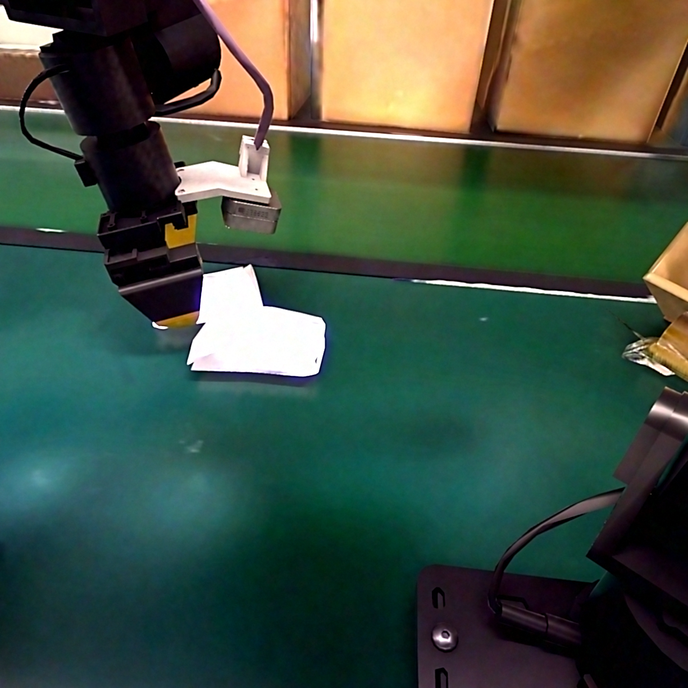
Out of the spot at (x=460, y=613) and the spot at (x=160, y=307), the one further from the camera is the spot at (x=160, y=307).
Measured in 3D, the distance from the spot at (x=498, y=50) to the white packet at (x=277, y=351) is 81.7 cm.
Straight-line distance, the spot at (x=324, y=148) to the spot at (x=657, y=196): 48.5 cm.
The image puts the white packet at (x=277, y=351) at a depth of 39.9 cm.
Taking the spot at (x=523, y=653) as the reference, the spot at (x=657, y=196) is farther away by 49.4 cm.
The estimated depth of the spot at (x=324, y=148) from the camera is 82.1 cm.
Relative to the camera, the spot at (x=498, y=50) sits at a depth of 93.2 cm.
